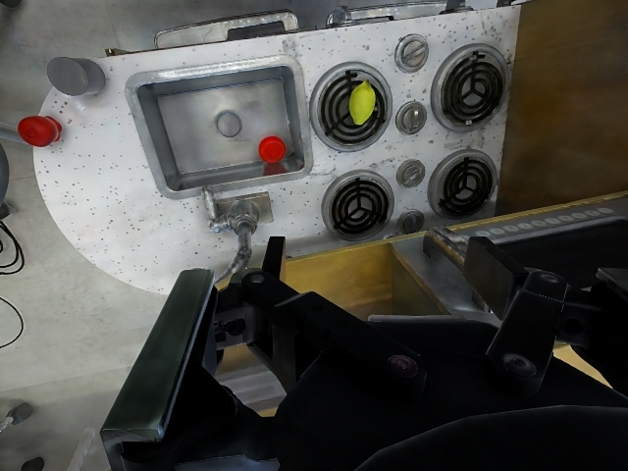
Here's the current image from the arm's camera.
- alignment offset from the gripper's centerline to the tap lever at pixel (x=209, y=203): Left by 18 centimetres, down by 10 centimetres.
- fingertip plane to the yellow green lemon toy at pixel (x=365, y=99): 37 centimetres.
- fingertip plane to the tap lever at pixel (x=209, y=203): 35 centimetres.
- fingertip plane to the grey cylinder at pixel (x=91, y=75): 32 centimetres.
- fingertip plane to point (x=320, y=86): 40 centimetres.
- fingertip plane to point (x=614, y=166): 27 centimetres.
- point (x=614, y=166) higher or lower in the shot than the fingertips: Higher.
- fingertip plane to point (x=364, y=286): 18 centimetres.
